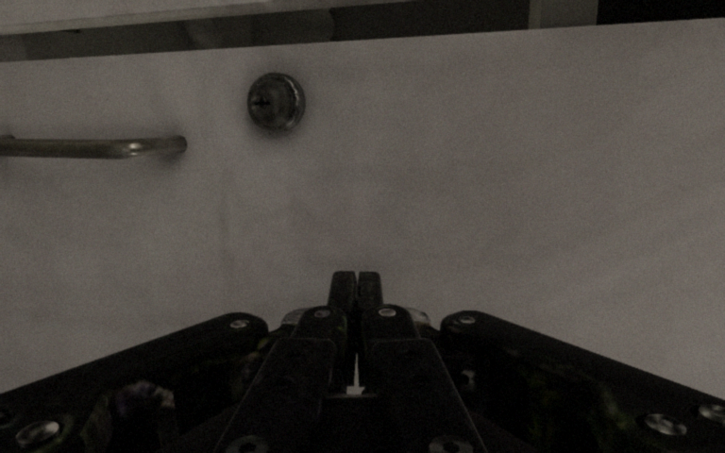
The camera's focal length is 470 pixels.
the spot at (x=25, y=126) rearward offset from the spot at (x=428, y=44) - 68 mm
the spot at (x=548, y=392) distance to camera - 90 mm
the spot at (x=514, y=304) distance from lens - 180 mm
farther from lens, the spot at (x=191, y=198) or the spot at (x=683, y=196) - The spot at (x=191, y=198)
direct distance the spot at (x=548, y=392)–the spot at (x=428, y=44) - 124 mm
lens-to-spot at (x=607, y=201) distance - 162 mm
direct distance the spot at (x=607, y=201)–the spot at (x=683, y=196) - 22 mm
